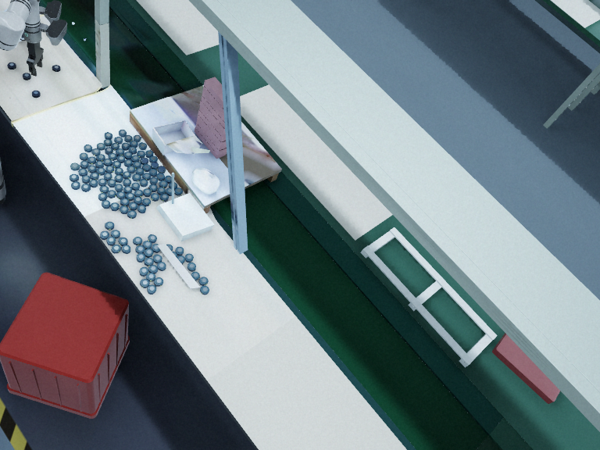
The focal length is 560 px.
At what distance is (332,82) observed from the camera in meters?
1.428

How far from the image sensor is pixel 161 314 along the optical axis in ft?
5.797

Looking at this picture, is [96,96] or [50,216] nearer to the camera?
[96,96]

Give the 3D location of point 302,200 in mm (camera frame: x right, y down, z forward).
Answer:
(11, -96, 2178)

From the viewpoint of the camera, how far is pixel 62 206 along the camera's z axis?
2.699 meters

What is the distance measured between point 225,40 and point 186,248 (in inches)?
29.38

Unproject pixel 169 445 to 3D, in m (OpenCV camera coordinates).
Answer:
(-0.525, 0.890, 2.259)

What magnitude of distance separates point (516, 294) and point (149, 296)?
1.110 meters

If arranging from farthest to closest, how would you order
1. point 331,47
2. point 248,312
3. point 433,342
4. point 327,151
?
point 327,151 → point 433,342 → point 248,312 → point 331,47

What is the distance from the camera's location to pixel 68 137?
2028 mm

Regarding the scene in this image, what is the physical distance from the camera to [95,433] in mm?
2207

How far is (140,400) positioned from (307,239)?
99.0 centimetres

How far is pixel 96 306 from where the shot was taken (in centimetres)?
205.2

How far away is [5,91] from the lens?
2062 millimetres

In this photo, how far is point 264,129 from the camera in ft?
7.618

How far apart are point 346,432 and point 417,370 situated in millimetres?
354

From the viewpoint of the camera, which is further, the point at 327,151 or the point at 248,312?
the point at 327,151
